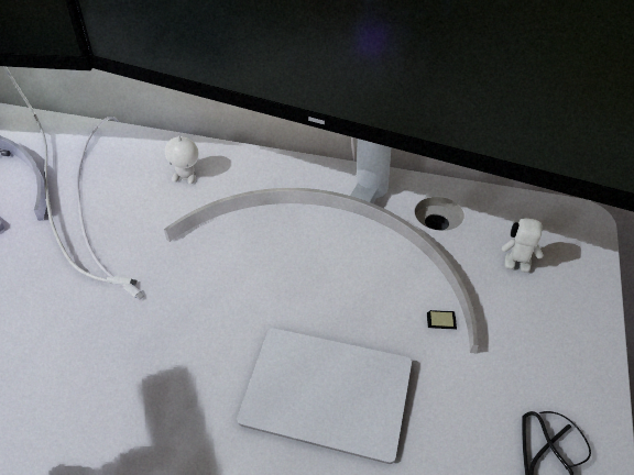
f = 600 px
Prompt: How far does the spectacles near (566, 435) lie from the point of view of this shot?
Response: Approx. 23.0 inches.

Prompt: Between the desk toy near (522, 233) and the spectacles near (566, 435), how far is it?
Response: Approx. 8.8 inches.

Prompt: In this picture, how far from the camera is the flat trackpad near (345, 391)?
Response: Approx. 24.2 inches.

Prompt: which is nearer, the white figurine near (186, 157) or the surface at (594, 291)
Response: The surface at (594, 291).

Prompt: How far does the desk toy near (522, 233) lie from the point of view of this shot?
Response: Approx. 27.2 inches.

